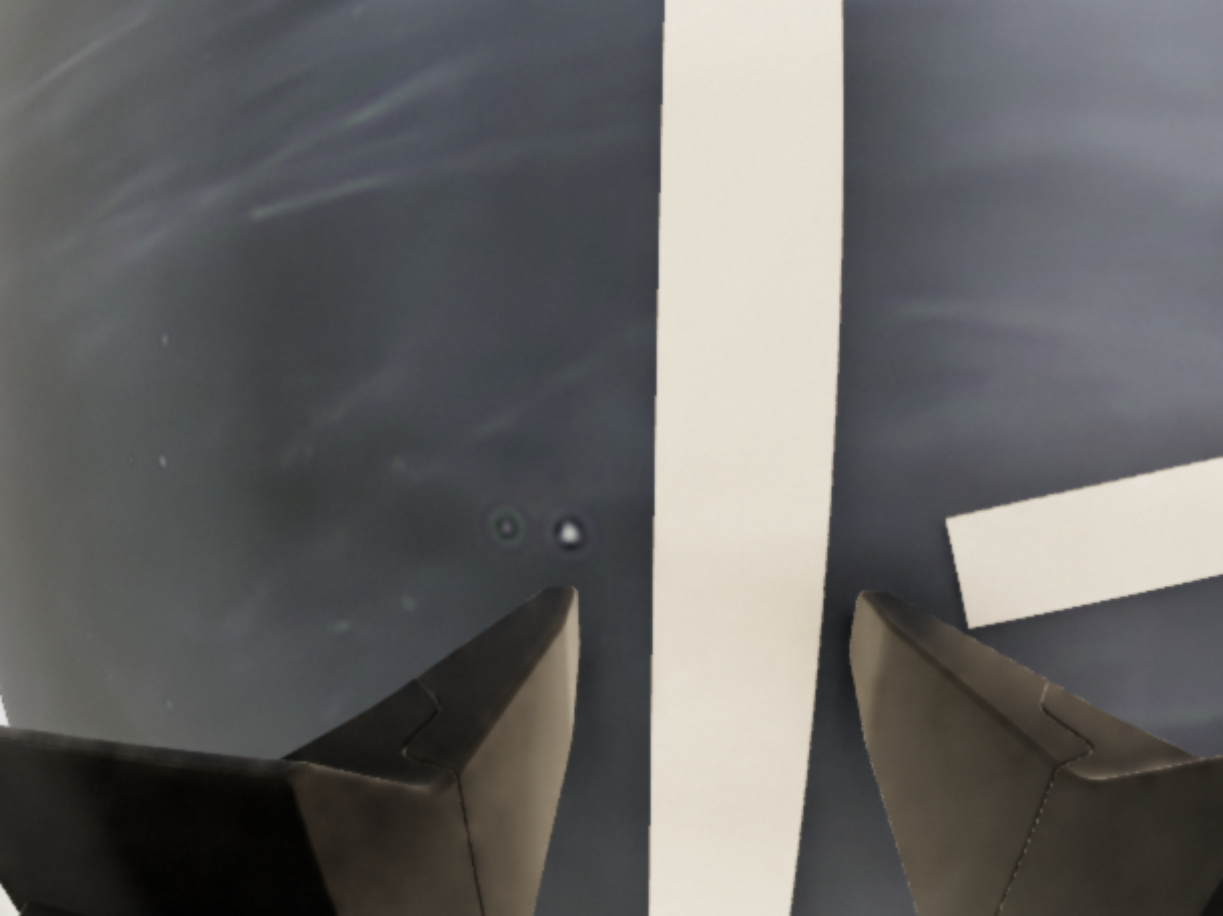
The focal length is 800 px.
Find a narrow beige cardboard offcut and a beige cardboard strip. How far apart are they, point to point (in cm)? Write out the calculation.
Narrow beige cardboard offcut: at (1035, 575), depth ≈ 10.5 cm
Beige cardboard strip: at (744, 366), depth ≈ 11.1 cm
Gap across the image ≈ 5.0 cm
Depth gap = 11.1 - 10.5 = 0.6 cm
Straight-line distance = √(gap across the image² + depth gap²) = √(5.0² + 0.6²) = 5.0 cm
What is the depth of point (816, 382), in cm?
10.8
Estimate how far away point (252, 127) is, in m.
0.128
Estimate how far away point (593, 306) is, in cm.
11.7
